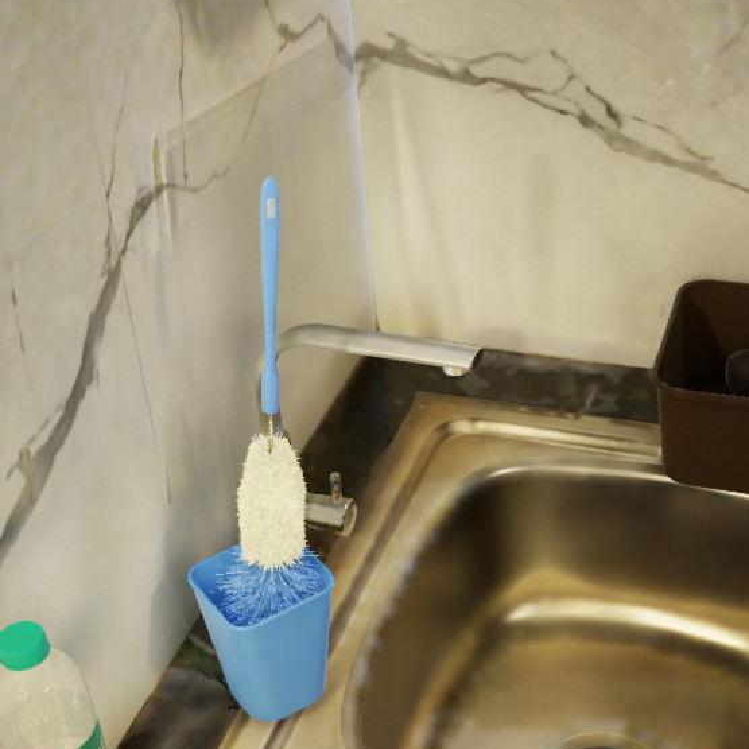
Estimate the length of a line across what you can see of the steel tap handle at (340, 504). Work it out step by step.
Actual size ≈ 3.5 cm
Endpoints: (314, 498), (356, 508)
Size in pixels = √((356 − 314)² + (508 − 498)²) = 43 px
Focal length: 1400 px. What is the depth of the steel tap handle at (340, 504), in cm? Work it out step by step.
Distance = focal length × actual size ÷ size in pixels = 1400 × 3.5 ÷ 43 = 114.0 cm
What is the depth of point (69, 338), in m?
0.856
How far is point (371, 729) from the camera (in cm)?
107.3
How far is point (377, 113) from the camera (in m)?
1.281
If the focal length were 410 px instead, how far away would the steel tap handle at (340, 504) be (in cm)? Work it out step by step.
Distance = focal length × actual size ÷ size in pixels = 410 × 3.5 ÷ 43 = 33.4 cm
